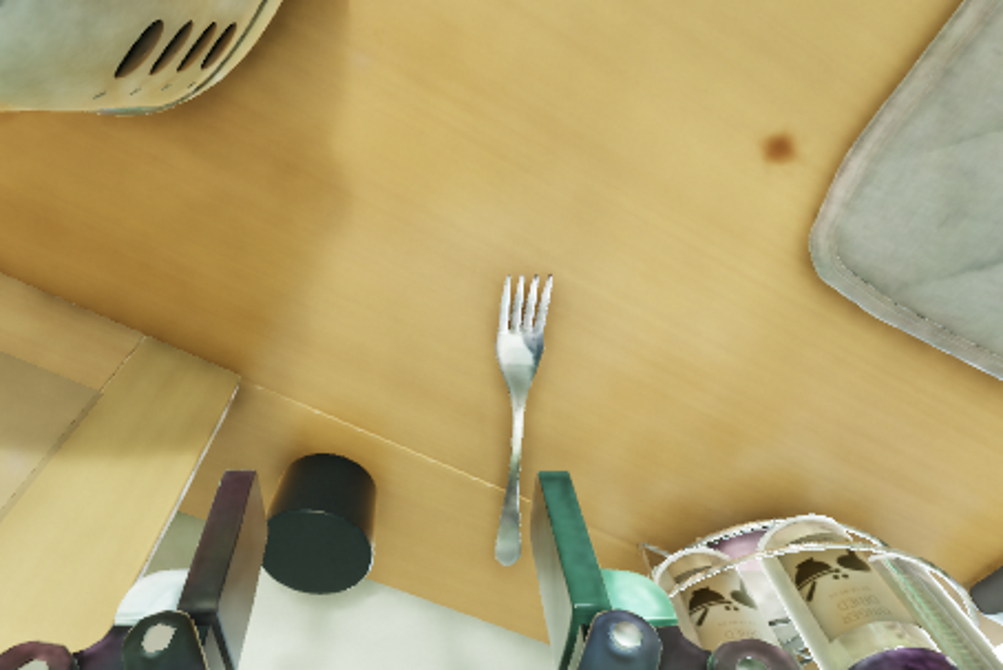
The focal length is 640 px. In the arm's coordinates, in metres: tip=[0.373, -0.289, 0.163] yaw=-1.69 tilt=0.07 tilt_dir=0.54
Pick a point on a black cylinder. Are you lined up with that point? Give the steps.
Black cylinder: at (308, 527)
Where the gripper would land: (421, 268)
Error right in the picture ≈ -0.051 m
Error up in the picture ≈ -0.108 m
Picture right, in the arm's axes = (cos(yaw), sin(yaw)) = (cos(-1.69), sin(-1.69)) = (-0.119, -0.993)
Picture up, in the arm's axes = (-sin(yaw), cos(yaw)) = (0.993, -0.119)
Move = error right × picture right + error up × picture up = -0.051 × (-0.119, -0.993) + (-0.108) × (0.993, -0.119) = (-0.101, 0.063) m
Goal = tip + move = (0.373, -0.289) + (-0.101, 0.063) = (0.272, -0.226) m
Distance to move = √((-0.101)² + 0.063²) = 0.119 m
Lined up (within 0.02 m)? 0.119 ≥ 0.02, so no
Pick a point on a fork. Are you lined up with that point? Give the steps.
Fork: at (526, 343)
Where the gripper would land: (421, 268)
Error right in the picture ≈ 0.047 m
Error up in the picture ≈ -0.034 m
Picture right, in the arm's axes = (cos(yaw), sin(yaw)) = (cos(-1.69), sin(-1.69)) = (-0.119, -0.993)
Picture up, in the arm's axes = (-sin(yaw), cos(yaw)) = (0.993, -0.119)
Move = error right × picture right + error up × picture up = 0.047 × (-0.119, -0.993) + (-0.034) × (0.993, -0.119) = (-0.039, -0.043) m
Goal = tip + move = (0.373, -0.289) + (-0.039, -0.043) = (0.334, -0.332) m
Distance to move = √((-0.039)² + (-0.043)²) = 0.058 m
Lined up (within 0.02 m)? 0.058 ≥ 0.02, so no
